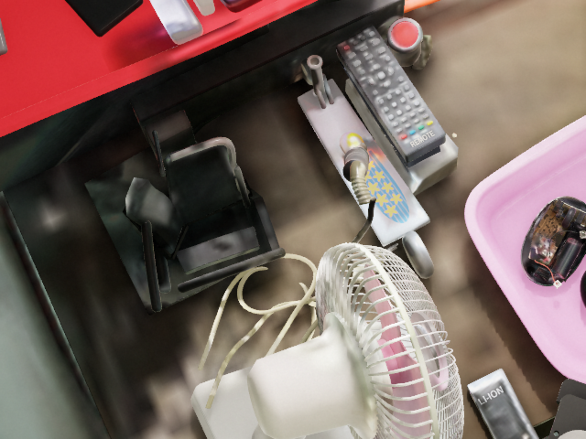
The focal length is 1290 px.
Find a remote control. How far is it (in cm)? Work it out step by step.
Position in the image: (410, 141)
Edge pixels: (370, 107), (410, 81)
Apparent span = sqrt((410 - 370)^2 + (107 - 81)^2) = 48 px
Physical span ≈ 4.5 cm
Distance = focal length * physical span / apparent span = 1290 * 4.5 / 48 = 120.9 cm
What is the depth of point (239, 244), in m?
1.20
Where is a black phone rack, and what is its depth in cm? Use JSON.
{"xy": [230, 234], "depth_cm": 120.7}
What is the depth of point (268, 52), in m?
1.21
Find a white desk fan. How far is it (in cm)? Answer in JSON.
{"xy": [345, 364], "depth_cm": 97.4}
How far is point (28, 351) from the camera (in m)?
1.12
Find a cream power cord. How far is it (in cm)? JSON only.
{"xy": [229, 356], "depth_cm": 117.8}
